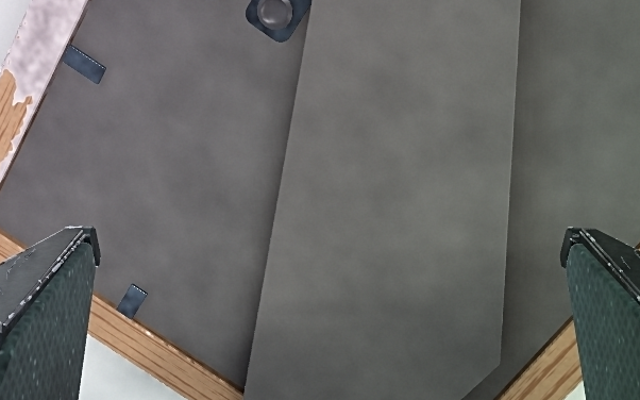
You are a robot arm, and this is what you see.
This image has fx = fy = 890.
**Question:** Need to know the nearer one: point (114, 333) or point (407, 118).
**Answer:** Going with point (407, 118).

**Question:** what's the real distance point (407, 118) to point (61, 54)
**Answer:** approx 6.4 centimeters

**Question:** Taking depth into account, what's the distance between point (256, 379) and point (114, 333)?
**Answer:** They're about 3.3 centimeters apart.

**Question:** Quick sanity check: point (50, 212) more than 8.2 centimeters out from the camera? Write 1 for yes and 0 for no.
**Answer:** 1

